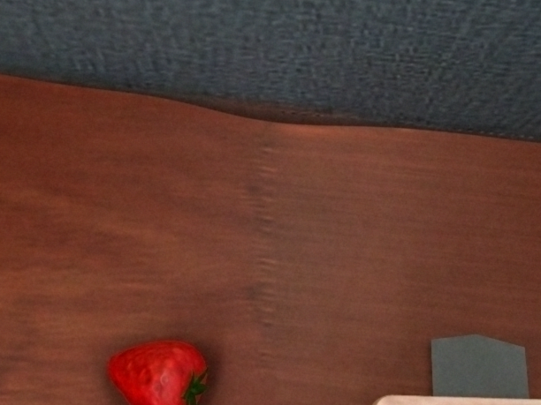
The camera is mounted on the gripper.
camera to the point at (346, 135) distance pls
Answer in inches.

16.2 in

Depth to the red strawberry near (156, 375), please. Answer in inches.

12.0 in

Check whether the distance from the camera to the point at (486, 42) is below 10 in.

no

